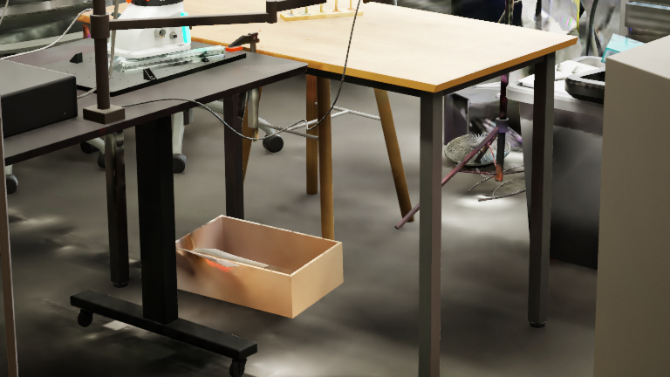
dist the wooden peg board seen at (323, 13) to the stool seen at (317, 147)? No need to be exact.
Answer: Best guess: 1.1 metres.
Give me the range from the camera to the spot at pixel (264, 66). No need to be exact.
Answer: About 4.5 metres.
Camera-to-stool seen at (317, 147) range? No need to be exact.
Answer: About 6.0 metres.
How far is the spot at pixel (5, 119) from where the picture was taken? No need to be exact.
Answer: 3.9 metres.
